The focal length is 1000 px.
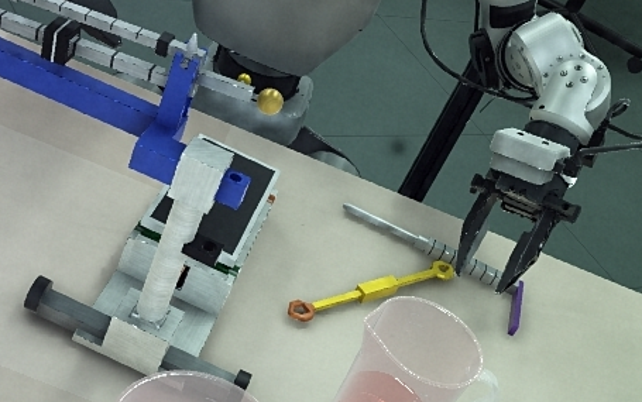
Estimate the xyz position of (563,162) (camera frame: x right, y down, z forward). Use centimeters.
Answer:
(18.0, -2.8, 74.9)

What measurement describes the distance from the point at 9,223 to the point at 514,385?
407 millimetres

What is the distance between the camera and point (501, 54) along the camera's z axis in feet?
3.00

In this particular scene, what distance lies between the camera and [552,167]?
742mm

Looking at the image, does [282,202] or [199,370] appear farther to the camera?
[282,202]

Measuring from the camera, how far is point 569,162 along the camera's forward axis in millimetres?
747

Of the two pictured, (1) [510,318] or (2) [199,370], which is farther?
(1) [510,318]

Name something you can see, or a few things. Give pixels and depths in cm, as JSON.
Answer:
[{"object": "pillar", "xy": [189, 172], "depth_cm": 56.6}, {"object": "poise", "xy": [55, 34], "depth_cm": 57.3}, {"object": "beam", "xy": [241, 89], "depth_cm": 57.4}, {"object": "segmented rod", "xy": [442, 253], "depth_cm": 87.7}, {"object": "yellow rod", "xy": [378, 287], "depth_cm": 80.2}]

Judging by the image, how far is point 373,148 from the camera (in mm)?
2518

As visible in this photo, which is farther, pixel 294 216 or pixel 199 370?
pixel 294 216

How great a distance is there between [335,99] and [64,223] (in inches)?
76.26

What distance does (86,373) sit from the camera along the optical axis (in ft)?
2.09

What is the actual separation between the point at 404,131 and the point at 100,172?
6.217ft

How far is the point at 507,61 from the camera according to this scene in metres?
0.89

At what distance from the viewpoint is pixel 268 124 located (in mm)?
1051

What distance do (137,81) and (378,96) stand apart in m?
1.71

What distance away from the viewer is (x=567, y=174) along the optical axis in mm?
748

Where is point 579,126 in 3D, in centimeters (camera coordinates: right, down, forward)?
(20.6, -6.0, 80.6)
